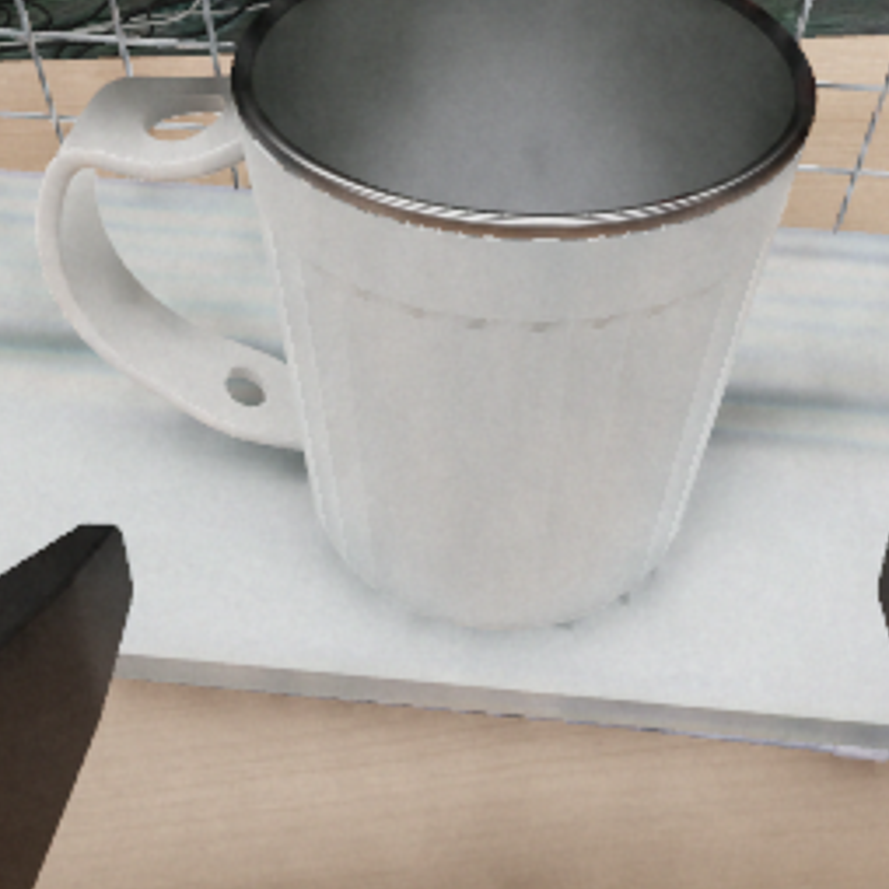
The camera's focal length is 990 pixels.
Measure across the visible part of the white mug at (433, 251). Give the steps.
Physical span ≈ 10.7 cm
Edge pixels: (70, 130), (737, 353)
Span in the image = √((737 − 70)² + (353 − 130)²) = 703 px
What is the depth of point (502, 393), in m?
0.14
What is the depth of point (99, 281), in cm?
18.2
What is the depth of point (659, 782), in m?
0.19
